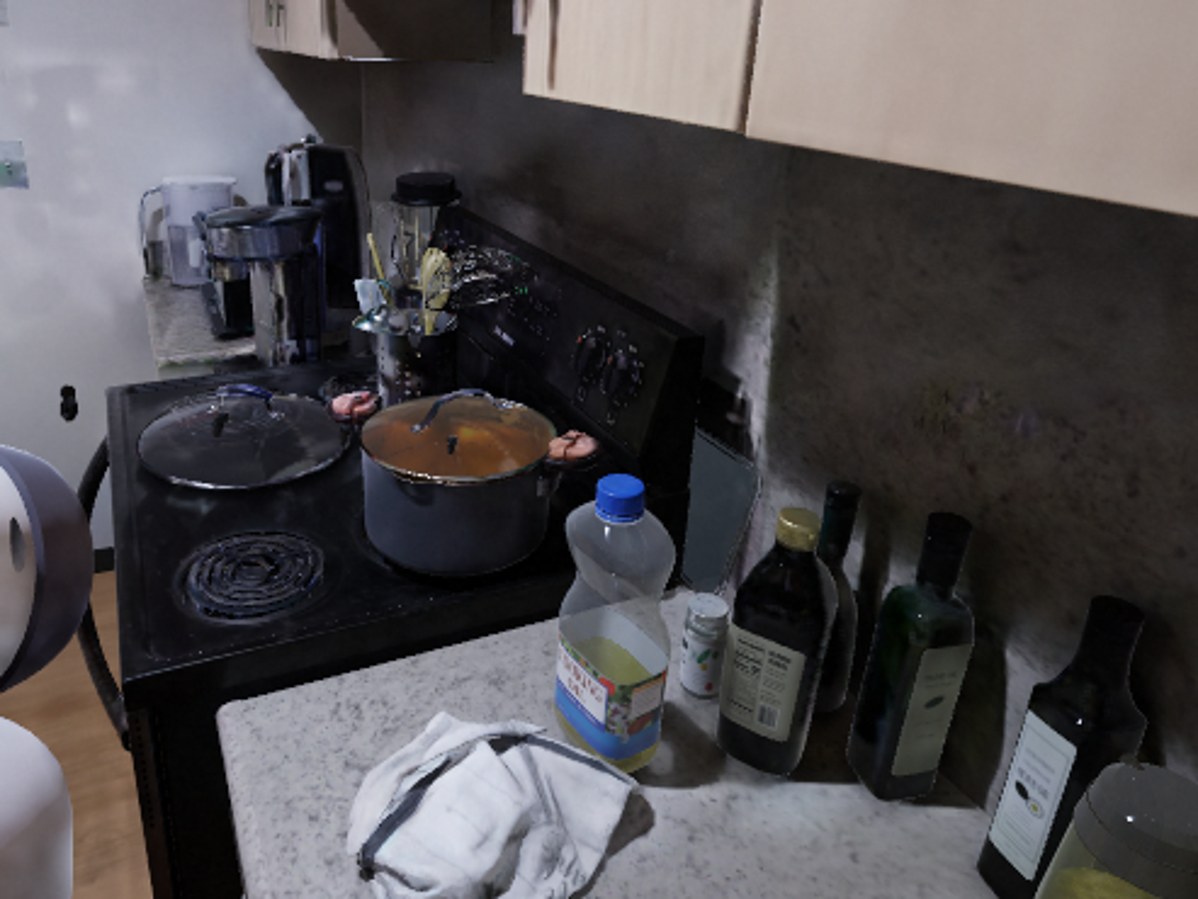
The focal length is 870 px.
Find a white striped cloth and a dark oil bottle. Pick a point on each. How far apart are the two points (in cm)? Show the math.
White striped cloth: pixel (516, 837), depth ≈ 69.3 cm
Dark oil bottle: pixel (910, 722), depth ≈ 74.0 cm
Gap across the image ≈ 34.5 cm
Depth gap = 74.0 - 69.3 = 4.7 cm
Total distance = √(gap across the image² + depth gap²) = √(34.5² + 4.7²) = 34.8 cm
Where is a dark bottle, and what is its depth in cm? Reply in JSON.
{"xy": [798, 635], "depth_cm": 73.9}
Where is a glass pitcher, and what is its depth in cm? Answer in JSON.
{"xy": [1162, 851], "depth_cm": 53.9}
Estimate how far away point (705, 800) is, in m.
0.77
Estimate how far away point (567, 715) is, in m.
0.81
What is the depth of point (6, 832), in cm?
23.2
